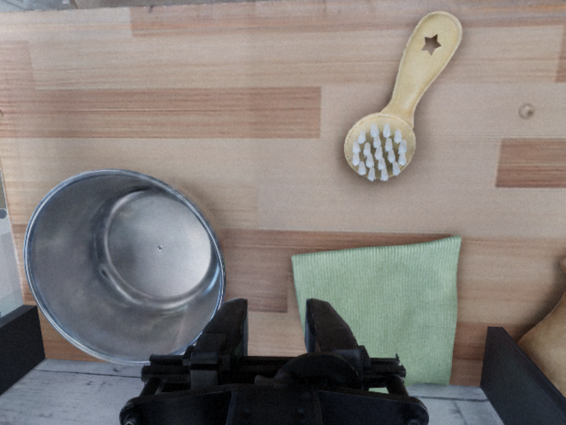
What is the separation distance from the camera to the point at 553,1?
0.19m

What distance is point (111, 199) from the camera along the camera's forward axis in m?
0.23

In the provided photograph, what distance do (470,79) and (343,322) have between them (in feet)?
0.52

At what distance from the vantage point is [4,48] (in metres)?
0.22

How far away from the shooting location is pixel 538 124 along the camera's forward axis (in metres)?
0.20

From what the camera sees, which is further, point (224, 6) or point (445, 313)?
point (445, 313)

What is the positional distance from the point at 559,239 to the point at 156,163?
259 mm

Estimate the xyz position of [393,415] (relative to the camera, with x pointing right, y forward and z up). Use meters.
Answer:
(0.036, 0.113, -0.066)

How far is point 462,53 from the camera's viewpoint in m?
0.20

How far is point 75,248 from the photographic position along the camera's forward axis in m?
0.23

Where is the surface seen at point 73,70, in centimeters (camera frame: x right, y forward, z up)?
(-13.2, 22.0, 9.0)

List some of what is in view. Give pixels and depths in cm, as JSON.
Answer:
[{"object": "yellow brush", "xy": [376, 154], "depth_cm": 18.8}, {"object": "metal bowl", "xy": [146, 275], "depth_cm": 24.5}]

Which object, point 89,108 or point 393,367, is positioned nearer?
point 393,367

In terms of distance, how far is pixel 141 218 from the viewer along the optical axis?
0.774 feet

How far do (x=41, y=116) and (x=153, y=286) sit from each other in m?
0.13

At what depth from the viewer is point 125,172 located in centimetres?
18.1

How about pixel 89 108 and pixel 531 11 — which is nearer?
pixel 531 11

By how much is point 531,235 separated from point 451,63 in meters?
0.12
